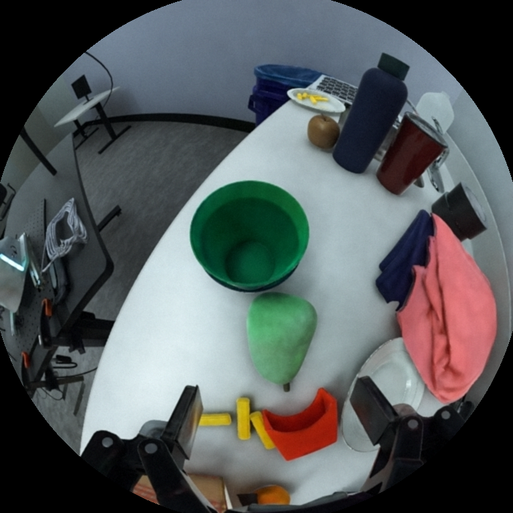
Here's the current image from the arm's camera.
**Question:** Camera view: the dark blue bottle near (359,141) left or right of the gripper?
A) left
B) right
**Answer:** B

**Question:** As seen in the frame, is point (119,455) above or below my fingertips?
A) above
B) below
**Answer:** B

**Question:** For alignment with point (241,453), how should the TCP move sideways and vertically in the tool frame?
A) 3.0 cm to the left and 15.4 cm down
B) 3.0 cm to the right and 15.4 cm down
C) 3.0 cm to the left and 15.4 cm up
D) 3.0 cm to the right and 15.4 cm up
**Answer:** A

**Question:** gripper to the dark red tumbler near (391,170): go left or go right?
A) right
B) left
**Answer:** A

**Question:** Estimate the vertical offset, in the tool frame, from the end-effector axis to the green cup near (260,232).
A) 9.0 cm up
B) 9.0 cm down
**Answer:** A

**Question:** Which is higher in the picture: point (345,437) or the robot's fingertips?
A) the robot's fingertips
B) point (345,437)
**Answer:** A

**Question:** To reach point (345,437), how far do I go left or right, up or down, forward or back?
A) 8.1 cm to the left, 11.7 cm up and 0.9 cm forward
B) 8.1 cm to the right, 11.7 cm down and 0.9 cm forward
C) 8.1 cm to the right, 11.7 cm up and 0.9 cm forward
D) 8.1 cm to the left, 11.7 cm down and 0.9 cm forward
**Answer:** B

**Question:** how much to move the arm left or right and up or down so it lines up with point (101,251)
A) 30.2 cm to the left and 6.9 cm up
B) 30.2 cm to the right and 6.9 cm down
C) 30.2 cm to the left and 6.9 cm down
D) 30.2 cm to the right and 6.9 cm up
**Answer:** A

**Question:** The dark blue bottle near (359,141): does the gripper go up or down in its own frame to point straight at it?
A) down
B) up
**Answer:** B

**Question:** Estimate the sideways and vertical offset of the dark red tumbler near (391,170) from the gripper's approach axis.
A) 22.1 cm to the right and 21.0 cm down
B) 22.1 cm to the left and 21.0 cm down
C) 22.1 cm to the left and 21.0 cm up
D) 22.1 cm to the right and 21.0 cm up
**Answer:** D

